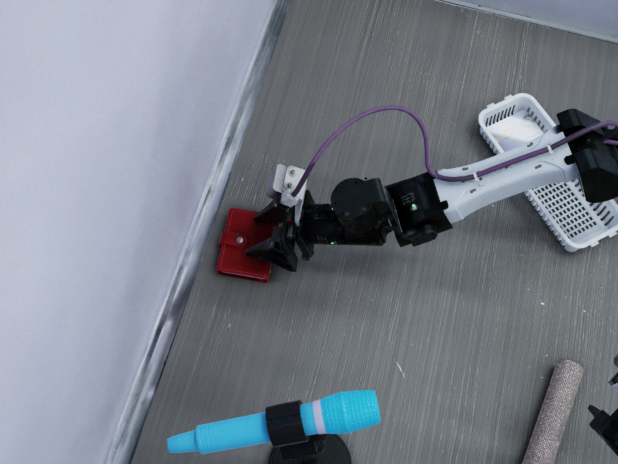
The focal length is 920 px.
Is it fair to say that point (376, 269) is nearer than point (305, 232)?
No

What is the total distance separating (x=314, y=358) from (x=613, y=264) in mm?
483

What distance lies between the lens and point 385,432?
1.27 metres

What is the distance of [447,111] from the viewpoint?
1.51 meters

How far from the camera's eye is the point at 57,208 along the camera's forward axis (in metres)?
0.83

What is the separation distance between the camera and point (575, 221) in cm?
142.4

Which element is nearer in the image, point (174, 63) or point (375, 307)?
point (174, 63)

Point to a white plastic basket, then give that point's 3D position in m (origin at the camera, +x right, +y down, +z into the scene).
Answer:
(589, 234), at (0.432, 0.003, 1.415)

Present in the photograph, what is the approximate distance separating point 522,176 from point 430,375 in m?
0.32

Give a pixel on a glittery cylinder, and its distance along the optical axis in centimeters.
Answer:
(542, 437), 123.5 centimeters

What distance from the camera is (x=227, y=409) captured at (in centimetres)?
127.4

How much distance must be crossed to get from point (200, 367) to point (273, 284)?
162mm

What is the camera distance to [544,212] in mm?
1384

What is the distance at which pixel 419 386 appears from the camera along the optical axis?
1.30 m

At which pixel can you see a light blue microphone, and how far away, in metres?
(349,407), 0.985 metres

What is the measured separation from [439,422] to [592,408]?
27.5cm

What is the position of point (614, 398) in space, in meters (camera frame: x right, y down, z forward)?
(0.435, 0.237, 1.306)

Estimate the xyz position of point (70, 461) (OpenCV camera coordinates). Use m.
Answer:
(-0.283, 0.272, 1.088)

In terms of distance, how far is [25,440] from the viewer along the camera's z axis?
2.968 ft
